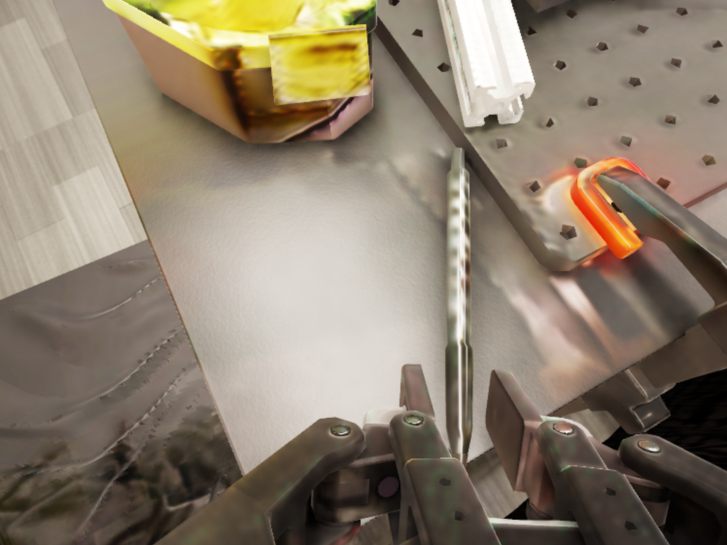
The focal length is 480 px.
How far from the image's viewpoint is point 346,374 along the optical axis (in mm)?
196

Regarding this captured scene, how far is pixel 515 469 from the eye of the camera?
13.3cm

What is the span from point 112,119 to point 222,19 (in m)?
0.103

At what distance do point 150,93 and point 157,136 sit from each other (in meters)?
0.028

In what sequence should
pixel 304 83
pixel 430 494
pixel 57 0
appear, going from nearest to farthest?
pixel 430 494 → pixel 304 83 → pixel 57 0

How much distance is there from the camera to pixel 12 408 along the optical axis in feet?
3.393

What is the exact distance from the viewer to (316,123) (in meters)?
0.224

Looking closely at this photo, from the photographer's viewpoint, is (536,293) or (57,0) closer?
(536,293)

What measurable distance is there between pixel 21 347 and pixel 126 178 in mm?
1111

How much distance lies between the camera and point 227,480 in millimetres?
970

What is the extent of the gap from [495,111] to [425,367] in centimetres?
11.6

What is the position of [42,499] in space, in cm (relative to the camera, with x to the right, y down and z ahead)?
(-65.2, 46.2, 98.2)

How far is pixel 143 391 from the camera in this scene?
1059mm

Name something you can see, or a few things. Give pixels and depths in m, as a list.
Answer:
- pen (459, 221): 0.209 m

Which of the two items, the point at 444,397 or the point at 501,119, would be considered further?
the point at 501,119

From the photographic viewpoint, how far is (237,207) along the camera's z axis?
0.740 feet

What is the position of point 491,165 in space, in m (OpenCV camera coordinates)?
(0.057, -0.048, 0.215)

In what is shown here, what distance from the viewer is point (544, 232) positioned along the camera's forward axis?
0.202 meters
